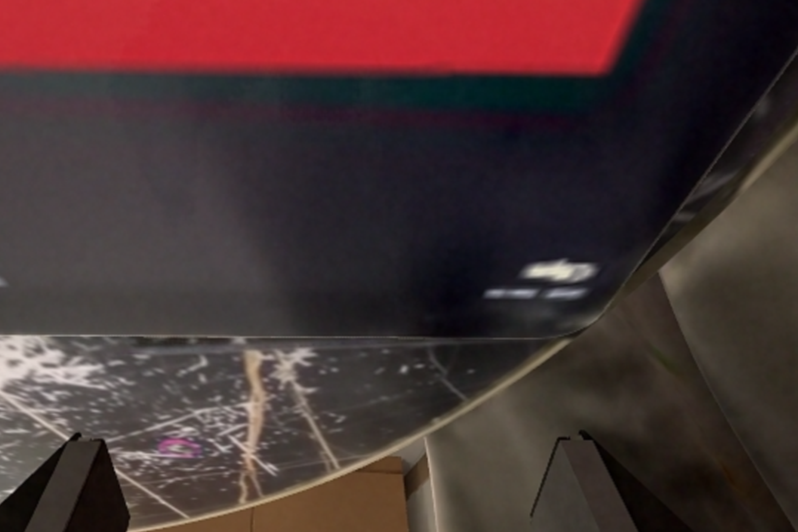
pixel (289, 217) forward offset from the gripper tips along the tool axis: 0.6 inches
pixel (46, 266) lateral side relative to the gripper: left
pixel (619, 51) L-R distance from jaws: 1.7 inches right
